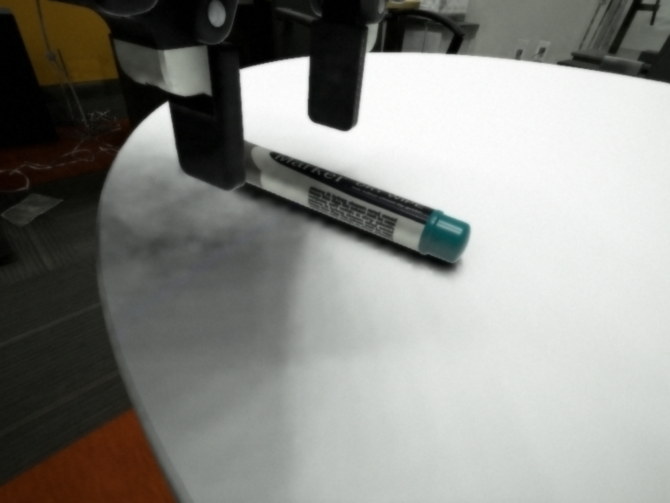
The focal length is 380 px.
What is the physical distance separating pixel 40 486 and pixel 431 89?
928 mm

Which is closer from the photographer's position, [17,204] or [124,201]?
[124,201]

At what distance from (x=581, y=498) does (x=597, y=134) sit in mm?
262

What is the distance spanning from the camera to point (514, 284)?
12.5 centimetres

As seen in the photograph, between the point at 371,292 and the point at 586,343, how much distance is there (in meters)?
0.062

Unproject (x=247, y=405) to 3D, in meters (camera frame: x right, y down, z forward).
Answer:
(-0.019, 0.034, 0.084)

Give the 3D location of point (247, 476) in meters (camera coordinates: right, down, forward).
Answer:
(-0.017, 0.043, 0.073)

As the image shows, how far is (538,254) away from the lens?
140mm

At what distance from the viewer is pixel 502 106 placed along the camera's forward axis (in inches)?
11.89

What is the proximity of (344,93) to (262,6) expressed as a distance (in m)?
1.884

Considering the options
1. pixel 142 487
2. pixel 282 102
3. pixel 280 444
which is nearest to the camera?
pixel 280 444

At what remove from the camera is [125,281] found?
0.112 m

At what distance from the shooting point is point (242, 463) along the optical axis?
0.075m

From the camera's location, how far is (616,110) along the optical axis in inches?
12.57

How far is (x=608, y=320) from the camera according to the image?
11.5 centimetres

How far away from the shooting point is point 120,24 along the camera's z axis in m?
0.078

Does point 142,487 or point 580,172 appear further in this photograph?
point 142,487

